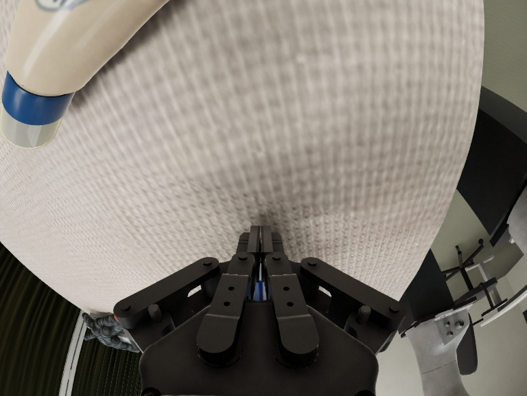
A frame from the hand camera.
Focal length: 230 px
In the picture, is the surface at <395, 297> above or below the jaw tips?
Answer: Below
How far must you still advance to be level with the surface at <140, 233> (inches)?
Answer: Approx. 0.9 in
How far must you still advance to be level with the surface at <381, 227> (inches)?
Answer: Approx. 0.8 in
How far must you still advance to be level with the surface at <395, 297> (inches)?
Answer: Approx. 3.3 in
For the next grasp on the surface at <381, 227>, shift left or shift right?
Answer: Right
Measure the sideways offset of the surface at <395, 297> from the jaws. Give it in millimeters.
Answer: 206 mm to the right
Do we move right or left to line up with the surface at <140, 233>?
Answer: Left
